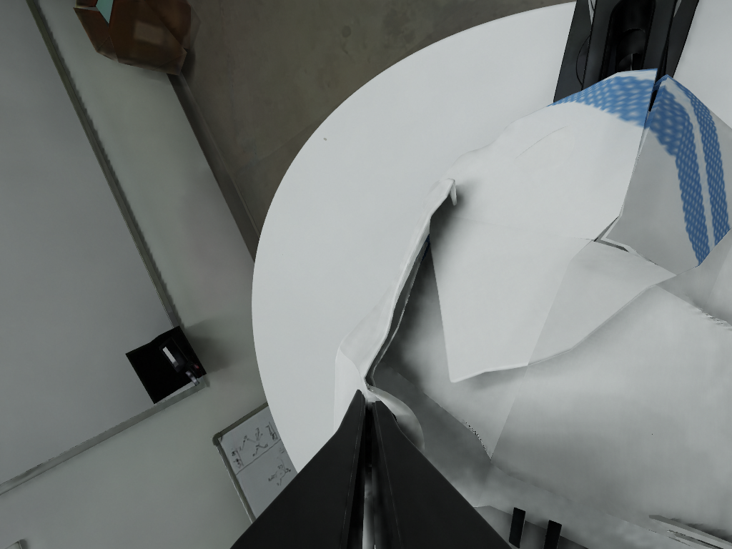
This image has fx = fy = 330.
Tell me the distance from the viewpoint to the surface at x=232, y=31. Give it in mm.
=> About 1484 mm from the camera.
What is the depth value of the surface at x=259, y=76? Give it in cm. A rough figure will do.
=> Somewhere near 145 cm.
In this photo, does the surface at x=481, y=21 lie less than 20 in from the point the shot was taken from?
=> No.
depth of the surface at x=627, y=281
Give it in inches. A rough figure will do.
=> That's 3 in.
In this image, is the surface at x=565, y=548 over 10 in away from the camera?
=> No.
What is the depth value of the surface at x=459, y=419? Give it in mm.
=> I'd say 108 mm.
